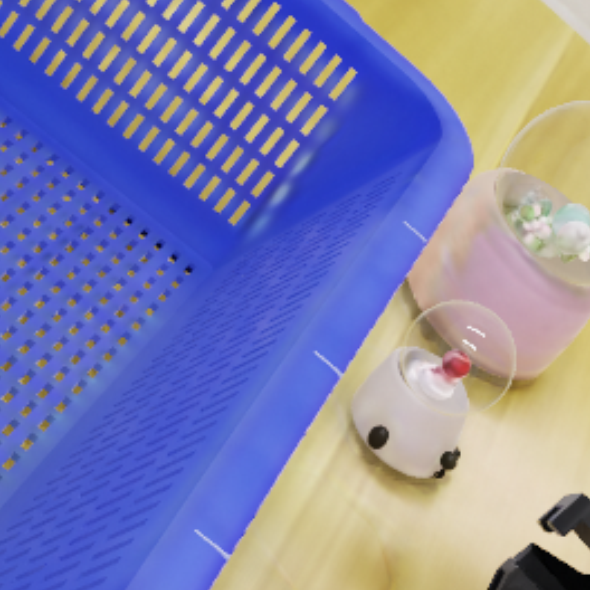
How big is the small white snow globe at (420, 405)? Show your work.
True span: about 6.9 cm
Edges: (384, 461), (486, 308)
Span in the image = sqrt((486 - 384)^2 + (461 - 308)^2) = 184 px
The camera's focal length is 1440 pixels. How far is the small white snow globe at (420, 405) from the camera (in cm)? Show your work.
Distance = focal length * true span / span in the image = 1440 * 6.9 / 184 = 54.0 cm
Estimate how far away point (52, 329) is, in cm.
47.2
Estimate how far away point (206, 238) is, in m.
0.540
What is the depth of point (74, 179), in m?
0.523
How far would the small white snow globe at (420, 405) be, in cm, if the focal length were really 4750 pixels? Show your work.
Distance = focal length * true span / span in the image = 4750 * 6.9 / 184 = 178.1 cm
